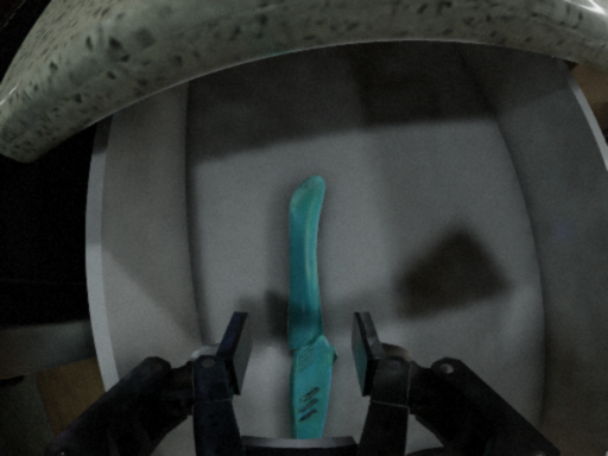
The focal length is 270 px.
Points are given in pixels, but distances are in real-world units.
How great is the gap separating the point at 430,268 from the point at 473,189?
6.5 cm

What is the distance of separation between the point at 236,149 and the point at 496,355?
23.6 centimetres

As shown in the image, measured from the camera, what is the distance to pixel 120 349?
3.54 inches

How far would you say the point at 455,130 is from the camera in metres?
0.169

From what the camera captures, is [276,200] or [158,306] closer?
[158,306]

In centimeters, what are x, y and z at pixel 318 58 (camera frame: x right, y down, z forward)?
(1.2, -13.9, 19.2)

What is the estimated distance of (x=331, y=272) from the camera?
0.162 meters

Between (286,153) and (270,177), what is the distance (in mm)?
20

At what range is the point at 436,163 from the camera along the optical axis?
6.57 inches

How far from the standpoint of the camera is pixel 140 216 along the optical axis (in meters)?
0.126

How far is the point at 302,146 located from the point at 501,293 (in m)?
0.172

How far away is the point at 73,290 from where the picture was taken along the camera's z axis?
110mm

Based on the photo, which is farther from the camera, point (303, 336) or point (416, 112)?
point (416, 112)

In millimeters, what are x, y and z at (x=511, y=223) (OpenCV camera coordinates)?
(147, -3, 153)

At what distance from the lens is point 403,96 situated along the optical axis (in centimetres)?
17.8

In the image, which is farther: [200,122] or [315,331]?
[200,122]

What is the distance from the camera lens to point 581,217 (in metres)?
0.099

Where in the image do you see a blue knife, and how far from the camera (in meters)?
(310, 369), 0.145 meters
